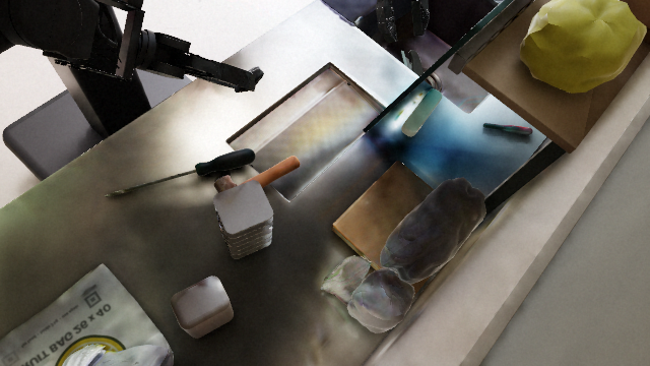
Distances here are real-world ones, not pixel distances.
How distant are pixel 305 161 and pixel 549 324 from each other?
642 millimetres

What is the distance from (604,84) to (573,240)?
389 millimetres

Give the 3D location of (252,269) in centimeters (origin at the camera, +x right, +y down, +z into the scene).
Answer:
(-12.3, 14.7, 74.0)

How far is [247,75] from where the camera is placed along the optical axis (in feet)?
2.207

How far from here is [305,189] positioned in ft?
2.683

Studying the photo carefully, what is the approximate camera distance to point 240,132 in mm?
860

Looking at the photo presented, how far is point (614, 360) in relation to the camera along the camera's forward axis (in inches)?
7.42

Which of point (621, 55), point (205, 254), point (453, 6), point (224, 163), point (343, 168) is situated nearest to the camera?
point (621, 55)

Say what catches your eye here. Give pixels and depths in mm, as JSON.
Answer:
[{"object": "yellow bag", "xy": [596, 50], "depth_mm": 538}, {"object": "hammer", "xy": [288, 163], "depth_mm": 801}]

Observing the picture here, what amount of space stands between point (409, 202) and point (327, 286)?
21.9cm

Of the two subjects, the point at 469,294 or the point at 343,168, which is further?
the point at 343,168

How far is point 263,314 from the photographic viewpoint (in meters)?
0.711

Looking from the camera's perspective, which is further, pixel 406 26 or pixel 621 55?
pixel 406 26

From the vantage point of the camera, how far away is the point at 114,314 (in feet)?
2.173

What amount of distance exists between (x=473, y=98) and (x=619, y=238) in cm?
100.0

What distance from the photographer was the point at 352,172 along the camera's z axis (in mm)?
847

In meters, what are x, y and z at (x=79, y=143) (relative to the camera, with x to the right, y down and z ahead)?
(-0.766, -0.122, 1.368)

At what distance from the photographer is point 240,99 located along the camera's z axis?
0.886 meters
